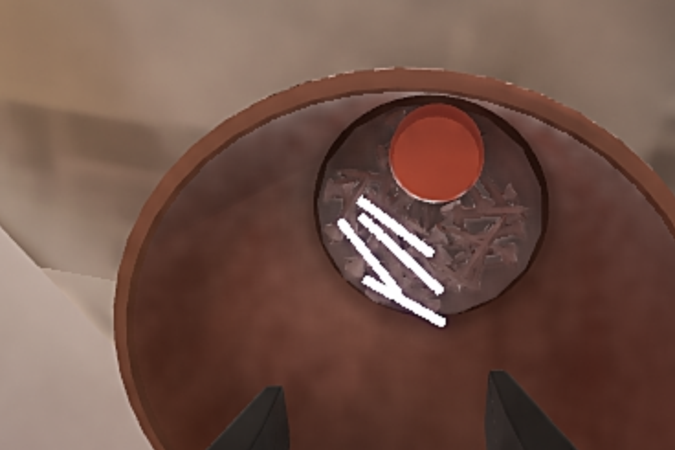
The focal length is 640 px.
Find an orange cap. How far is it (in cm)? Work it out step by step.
Position in the image: (420, 155)
Edges: (436, 104), (436, 202)
Size in pixels = 202 − 104 = 98 px
Real size ≈ 2.9 cm
Distance = focal length × real size / size in pixels = 640 × 2.9 / 98 = 18.9 cm
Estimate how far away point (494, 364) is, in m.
0.210
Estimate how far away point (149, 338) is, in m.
0.142
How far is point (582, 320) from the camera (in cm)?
18.6
